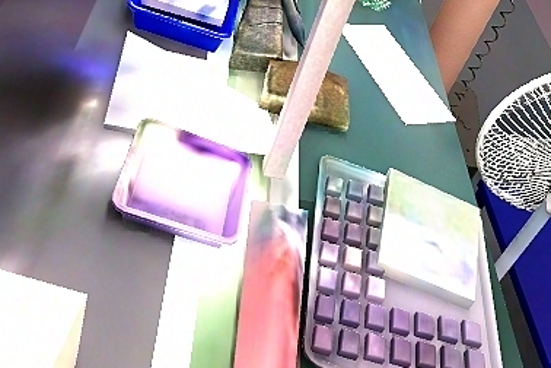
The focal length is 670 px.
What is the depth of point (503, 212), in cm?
184.9
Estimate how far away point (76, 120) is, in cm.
120.3
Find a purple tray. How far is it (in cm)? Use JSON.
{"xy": [162, 194], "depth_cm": 112.9}
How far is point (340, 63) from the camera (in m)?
1.606
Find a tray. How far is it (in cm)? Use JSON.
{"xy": [340, 324], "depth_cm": 104.3}
